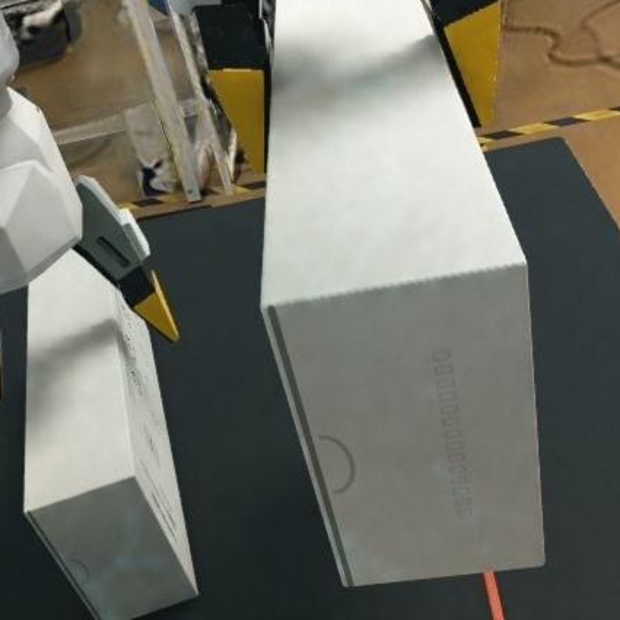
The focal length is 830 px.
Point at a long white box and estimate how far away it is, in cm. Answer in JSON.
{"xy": [381, 345], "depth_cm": 19.8}
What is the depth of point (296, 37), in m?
0.333
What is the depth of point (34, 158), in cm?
41.8
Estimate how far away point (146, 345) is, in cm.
67.3
